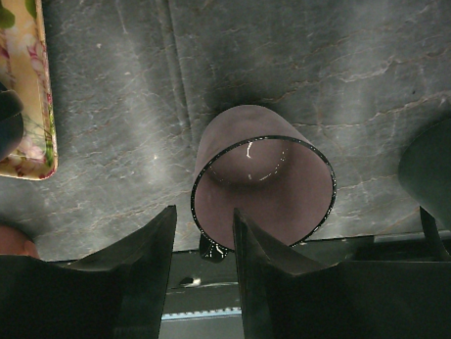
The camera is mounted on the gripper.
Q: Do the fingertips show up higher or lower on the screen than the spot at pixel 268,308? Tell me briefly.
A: In the photo, the fingertips appear higher than the spot at pixel 268,308.
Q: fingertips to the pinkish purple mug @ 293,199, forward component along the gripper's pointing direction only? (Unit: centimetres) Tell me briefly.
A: 3.4 cm in the pointing direction.
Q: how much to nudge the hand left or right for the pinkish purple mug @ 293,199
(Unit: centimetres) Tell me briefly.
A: Something like 7.0 cm right.
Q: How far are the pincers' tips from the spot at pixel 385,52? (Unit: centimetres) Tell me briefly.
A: It's 18.5 cm.
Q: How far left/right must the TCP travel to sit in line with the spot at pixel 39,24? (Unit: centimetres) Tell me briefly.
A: It comes to 10.9 cm left.
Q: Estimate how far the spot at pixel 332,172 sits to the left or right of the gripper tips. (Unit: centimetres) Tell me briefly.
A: Probably 7.4 cm right.
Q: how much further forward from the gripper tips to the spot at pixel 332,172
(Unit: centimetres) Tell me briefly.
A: Something like 1.4 cm.
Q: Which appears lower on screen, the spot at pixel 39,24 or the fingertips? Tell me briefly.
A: The fingertips are lower in the shot.
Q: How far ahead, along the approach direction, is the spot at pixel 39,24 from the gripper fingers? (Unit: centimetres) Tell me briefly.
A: 9.9 cm in the pointing direction.
